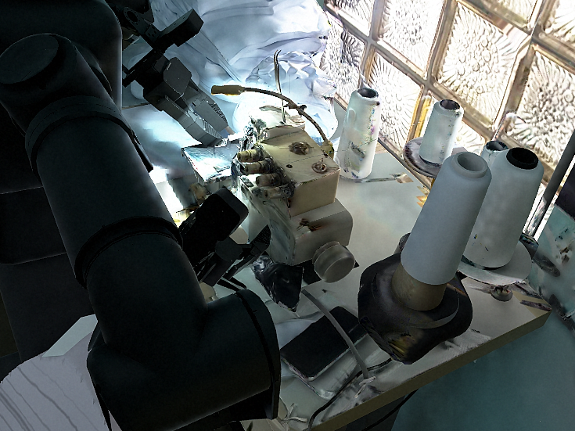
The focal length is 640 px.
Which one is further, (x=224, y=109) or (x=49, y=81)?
(x=224, y=109)

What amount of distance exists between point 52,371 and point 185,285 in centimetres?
43.9

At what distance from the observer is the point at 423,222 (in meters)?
0.73

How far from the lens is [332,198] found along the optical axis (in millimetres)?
1008

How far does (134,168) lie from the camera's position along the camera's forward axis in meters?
0.52

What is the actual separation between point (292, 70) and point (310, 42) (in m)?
0.16

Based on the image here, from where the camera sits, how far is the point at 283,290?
0.99 m

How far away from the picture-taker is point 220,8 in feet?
4.26

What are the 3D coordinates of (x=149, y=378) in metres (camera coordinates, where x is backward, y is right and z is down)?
(-0.424, -0.092, 0.109)

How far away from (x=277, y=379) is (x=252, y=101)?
34.27 inches

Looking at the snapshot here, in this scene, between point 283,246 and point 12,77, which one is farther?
point 283,246

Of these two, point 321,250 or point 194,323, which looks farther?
point 321,250

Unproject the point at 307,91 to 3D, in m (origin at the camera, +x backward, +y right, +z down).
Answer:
(-1.267, 0.039, -0.246)

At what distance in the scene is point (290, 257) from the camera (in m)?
0.98

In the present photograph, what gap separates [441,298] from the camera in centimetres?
81.5

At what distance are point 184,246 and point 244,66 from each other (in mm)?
628

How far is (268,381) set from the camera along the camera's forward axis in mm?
461

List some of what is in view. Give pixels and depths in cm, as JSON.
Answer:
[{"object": "black phone", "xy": [326, 346], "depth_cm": 91.2}, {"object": "white thread cone", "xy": [437, 242], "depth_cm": 72.8}, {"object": "black crumpled scrap", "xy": [289, 286], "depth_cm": 99.0}]
